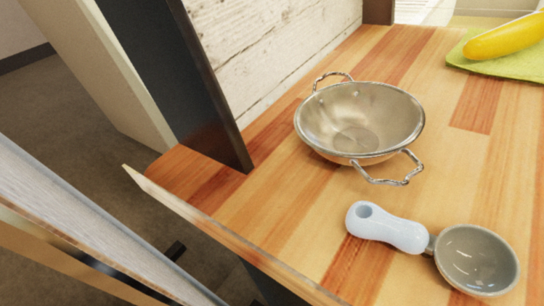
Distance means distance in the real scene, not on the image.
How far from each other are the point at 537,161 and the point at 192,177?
25.7 centimetres

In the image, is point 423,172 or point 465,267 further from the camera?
point 423,172

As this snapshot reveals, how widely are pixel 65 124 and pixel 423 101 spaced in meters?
1.763

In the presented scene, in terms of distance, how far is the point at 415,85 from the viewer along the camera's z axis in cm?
25.7

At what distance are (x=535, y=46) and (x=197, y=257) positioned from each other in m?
0.806

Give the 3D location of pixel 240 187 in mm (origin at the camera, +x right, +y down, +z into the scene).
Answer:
(-22, 27, 207)

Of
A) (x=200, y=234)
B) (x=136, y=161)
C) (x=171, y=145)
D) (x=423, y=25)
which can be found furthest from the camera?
(x=136, y=161)

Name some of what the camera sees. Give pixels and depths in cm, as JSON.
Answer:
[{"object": "ice cream scoop", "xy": [485, 257], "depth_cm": 12.6}, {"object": "yellow banana", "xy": [490, 43], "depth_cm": 23.3}, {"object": "silver metal bowl", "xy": [351, 114], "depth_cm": 23.6}]

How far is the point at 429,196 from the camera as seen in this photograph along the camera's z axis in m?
0.165

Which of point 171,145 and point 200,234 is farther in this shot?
point 171,145

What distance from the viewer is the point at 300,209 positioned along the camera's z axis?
7.08 inches

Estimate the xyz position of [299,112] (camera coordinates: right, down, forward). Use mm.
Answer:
(24, -33, 213)

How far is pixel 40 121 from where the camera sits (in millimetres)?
1584

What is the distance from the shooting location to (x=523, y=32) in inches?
9.18

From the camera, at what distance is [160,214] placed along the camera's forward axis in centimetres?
90.5

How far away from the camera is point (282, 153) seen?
22.5cm

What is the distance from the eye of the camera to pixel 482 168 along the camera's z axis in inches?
6.76

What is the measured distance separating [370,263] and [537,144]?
15.8 centimetres
